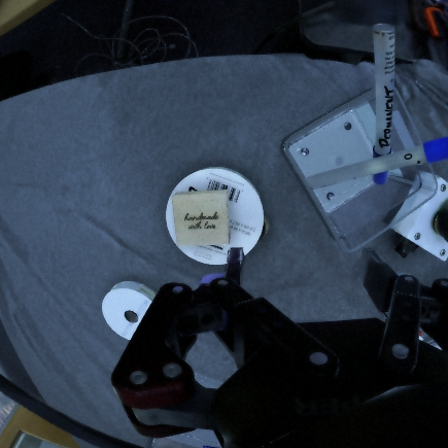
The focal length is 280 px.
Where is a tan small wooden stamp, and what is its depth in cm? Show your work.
Position in the image: (204, 212)
Edge pixels: (199, 190), (202, 245)
Apparent size = √((202 - 199)² + (245 - 190)²) = 55 px
Real size ≈ 5.1 cm
Depth = focal length · real size / apparent size = 280 · 5.1 / 55 = 26.0 cm
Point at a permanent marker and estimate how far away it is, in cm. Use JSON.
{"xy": [383, 114], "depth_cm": 18.0}
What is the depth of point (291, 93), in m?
0.262
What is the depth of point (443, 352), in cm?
7.4
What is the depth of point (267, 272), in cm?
32.0
